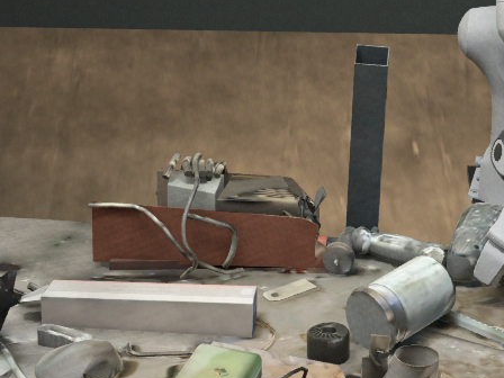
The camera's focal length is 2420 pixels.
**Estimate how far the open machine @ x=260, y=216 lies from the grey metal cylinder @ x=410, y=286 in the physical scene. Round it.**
0.4 meters

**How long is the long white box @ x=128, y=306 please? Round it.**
0.4 meters

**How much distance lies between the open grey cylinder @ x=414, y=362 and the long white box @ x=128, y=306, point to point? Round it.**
0.5 meters

